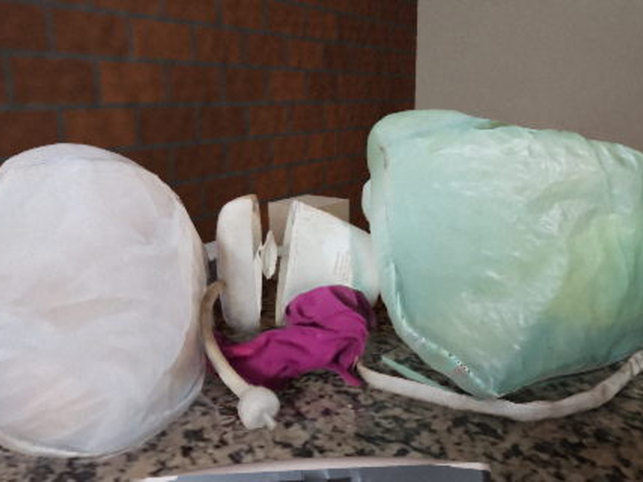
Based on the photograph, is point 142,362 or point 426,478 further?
point 142,362

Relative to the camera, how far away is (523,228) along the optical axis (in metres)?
0.402

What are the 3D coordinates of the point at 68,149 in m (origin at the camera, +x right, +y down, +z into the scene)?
(-0.156, -0.056, 0.362)

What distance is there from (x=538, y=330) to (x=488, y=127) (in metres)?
0.147

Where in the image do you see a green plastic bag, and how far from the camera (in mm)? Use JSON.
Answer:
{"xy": [449, 216], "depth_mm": 421}

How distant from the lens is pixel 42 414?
0.360 m

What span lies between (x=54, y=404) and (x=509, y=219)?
0.317 metres

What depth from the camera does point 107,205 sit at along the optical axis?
331 mm

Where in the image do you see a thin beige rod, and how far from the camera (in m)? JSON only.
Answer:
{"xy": [259, 413], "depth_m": 0.378}

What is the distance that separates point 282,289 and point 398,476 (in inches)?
22.61

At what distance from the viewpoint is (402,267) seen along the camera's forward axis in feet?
1.486

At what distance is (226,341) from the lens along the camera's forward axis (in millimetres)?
470

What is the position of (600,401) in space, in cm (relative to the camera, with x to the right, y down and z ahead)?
(20.6, 11.9, 43.2)

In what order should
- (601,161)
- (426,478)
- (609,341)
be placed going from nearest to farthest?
(426,478)
(601,161)
(609,341)

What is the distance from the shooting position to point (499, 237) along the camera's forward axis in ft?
1.339

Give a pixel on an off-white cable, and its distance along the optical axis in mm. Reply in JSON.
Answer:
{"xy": [568, 408], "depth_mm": 421}

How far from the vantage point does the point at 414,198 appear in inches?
17.28

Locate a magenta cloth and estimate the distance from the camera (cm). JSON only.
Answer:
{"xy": [345, 324], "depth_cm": 48.5}

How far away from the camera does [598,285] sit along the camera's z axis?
41.1 centimetres

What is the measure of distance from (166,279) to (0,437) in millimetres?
155

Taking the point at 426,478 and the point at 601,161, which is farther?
the point at 601,161
